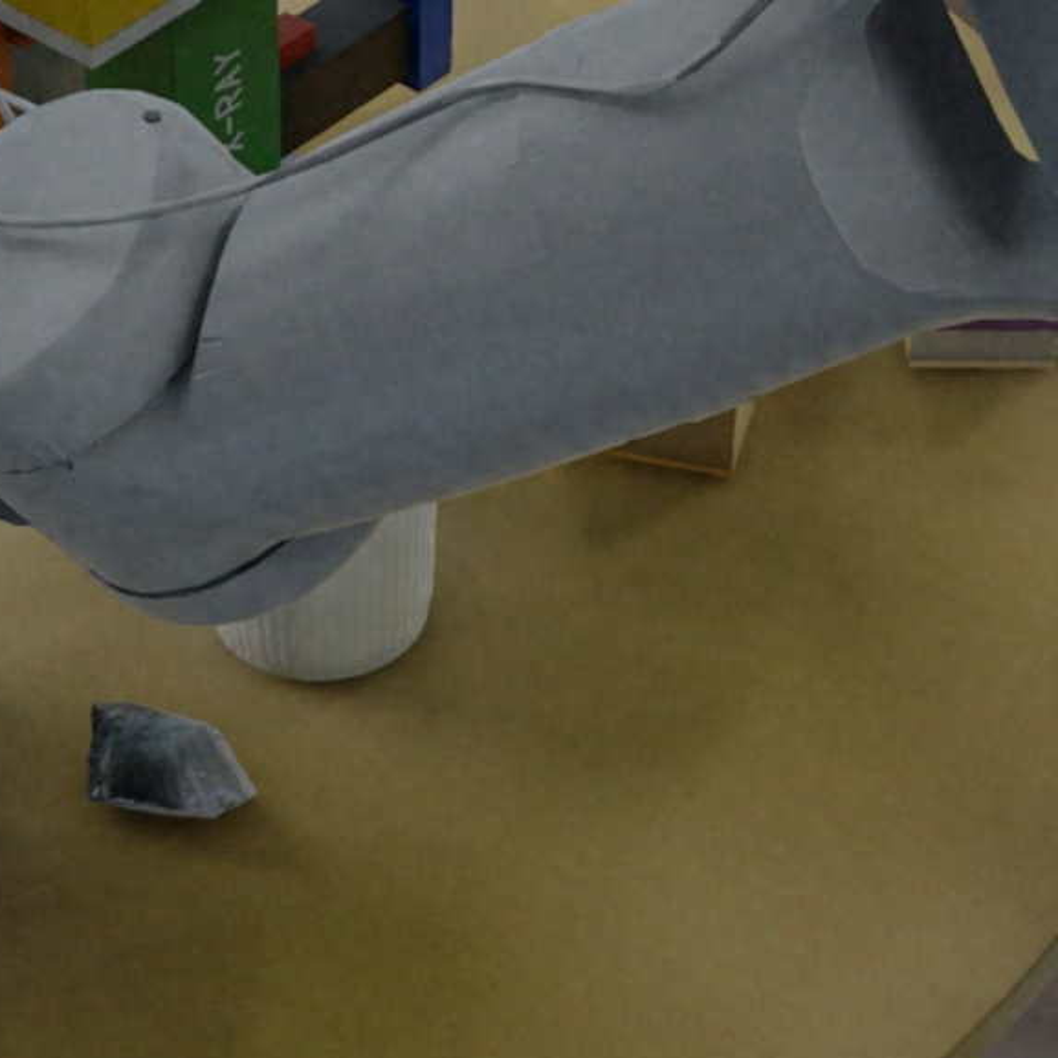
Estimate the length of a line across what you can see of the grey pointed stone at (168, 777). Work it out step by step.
Actual size ≈ 3.6 cm
Edges: (161, 814), (180, 717)
Apparent size = sqrt((180 - 161)^2 + (814 - 717)^2) = 99 px
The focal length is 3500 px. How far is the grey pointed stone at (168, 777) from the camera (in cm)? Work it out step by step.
Depth = focal length * actual size / apparent size = 3500 * 3.6 / 99 = 127.3 cm
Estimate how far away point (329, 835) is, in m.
1.232
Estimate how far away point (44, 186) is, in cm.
83.3
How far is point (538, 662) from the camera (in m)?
1.292
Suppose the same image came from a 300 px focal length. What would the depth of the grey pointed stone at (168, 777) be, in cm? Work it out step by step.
Depth = focal length * actual size / apparent size = 300 * 3.6 / 99 = 10.9 cm
